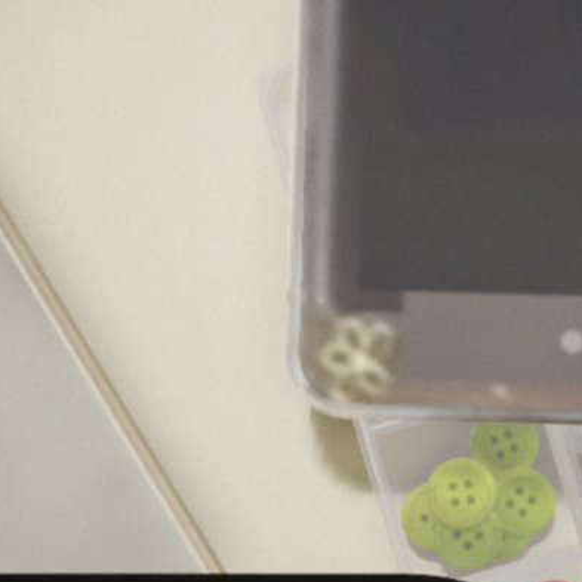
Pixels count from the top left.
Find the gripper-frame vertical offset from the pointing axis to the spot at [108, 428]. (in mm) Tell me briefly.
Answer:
It's 30 mm down in the gripper's frame.
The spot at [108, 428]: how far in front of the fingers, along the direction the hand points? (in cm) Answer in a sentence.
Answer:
The along-axis distance from the fingertips to the spot at [108, 428] works out to 6.4 cm.
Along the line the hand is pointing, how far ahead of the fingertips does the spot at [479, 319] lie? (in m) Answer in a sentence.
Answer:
Ignoring sideways offset, the spot at [479, 319] is ahead of the fingertips along the gripper's axis by 0.057 m.
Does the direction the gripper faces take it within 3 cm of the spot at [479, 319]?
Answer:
yep
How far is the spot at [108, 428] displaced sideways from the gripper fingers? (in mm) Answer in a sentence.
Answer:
The horizontal offset in the image from the tool tip to the spot at [108, 428] is 51 mm left.
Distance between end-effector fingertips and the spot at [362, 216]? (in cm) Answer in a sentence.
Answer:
Distance from the claw tips to the spot at [362, 216] is estimated at 6.4 cm.
